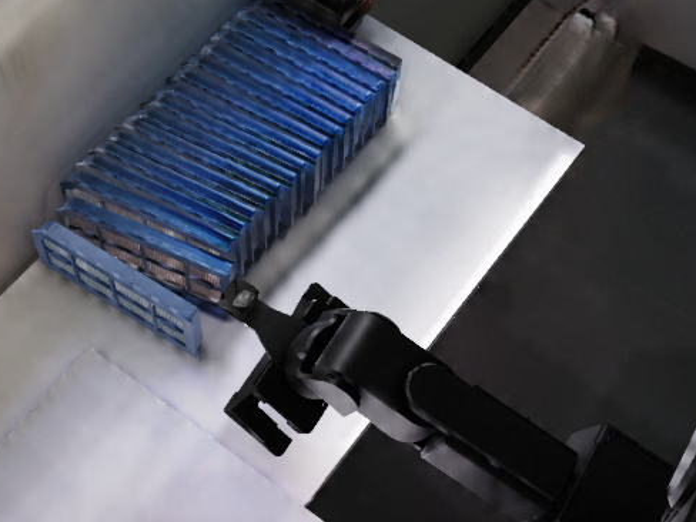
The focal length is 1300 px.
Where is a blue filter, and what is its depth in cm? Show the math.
Pixel: (144, 294)
Endpoints: (31, 231), (202, 336)
Apparent size = sqrt((202 - 31)^2 + (336 - 231)^2) = 201 px
Actual size: about 20.9 cm
Depth = focal length * actual size / apparent size = 1300 * 20.9 / 201 = 135.2 cm
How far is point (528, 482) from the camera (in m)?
1.009
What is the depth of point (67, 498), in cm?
125.9
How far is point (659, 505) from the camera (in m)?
1.023
